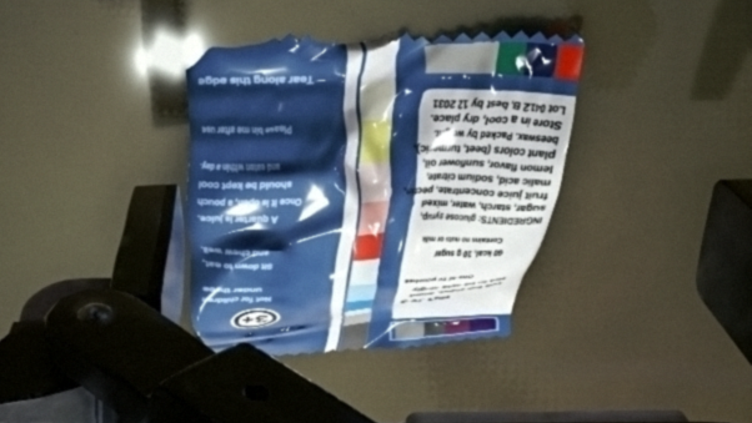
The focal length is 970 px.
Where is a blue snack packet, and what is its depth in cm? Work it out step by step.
Pixel: (427, 170)
Endpoints: (186, 196), (559, 189)
Span in the image = √((559 − 186)² + (196 − 189)²) = 373 px
Real span ≈ 6.5 cm
Depth = focal length × real span ÷ span in the image = 970 × 6.5 ÷ 373 = 16.9 cm
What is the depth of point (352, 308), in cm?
19.5
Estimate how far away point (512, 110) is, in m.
0.16
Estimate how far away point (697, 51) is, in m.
0.17
